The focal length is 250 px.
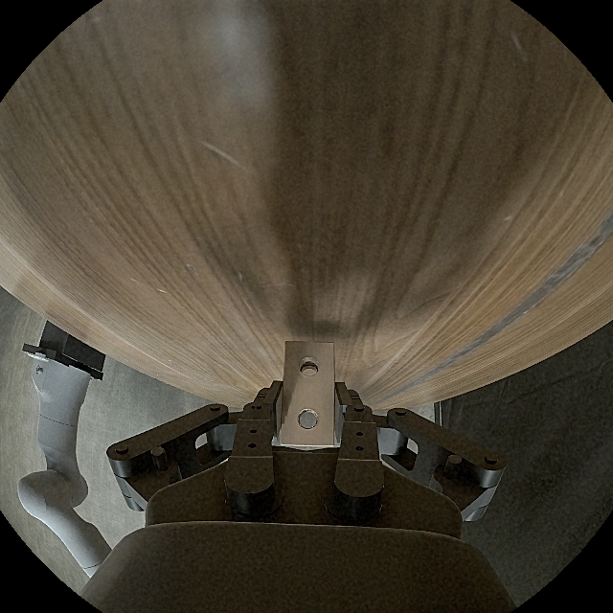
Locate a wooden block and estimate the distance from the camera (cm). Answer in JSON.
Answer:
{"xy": [319, 386], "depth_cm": 13.8}

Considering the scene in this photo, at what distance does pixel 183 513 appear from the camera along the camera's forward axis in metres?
0.041

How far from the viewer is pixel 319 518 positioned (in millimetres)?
45

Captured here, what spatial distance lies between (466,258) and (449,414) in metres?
0.848

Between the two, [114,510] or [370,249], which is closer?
[370,249]

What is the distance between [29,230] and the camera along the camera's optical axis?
0.072m

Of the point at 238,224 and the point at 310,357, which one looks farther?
the point at 310,357

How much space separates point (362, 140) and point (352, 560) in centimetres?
8.3

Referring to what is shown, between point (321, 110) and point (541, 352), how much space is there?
0.433m

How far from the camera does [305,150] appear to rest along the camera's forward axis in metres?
0.062

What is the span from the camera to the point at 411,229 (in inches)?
3.43

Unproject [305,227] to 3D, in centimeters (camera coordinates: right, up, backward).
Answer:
(-0.1, 2.9, -8.9)

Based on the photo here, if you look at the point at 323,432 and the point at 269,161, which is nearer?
the point at 269,161

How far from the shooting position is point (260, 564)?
1.5 centimetres

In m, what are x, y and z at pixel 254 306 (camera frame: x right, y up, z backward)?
(-0.030, 0.000, -0.146)

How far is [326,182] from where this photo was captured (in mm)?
71

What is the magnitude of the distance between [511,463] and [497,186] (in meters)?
0.634

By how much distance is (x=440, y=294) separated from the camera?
0.128m
